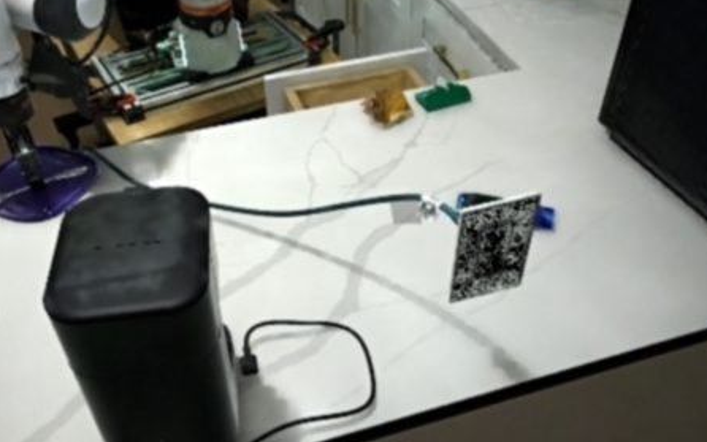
distance camera the black box-shaped appliance near [154, 244]
Use millimeters.
approximately 639 mm
Identify whichever of the point at [54, 165] and the point at [314, 342] lies farther from the camera.
the point at [54, 165]
Any idea how far the point at [438, 298] is from the point at [54, 165] (millimeters)?
approximately 664 mm
How far is the point at [382, 100] from where the picture was taken (millimeters)?
approximately 1206 mm
Work out how far the point at [438, 298] is from the camera's viewpoint. Use millimeters.
approximately 928 mm
What's the distance from my viewpoint to the point at [585, 289] (millimeters)?
approximately 941 mm
depth check: the point at [306, 80] beyond the point at [530, 311]?
yep
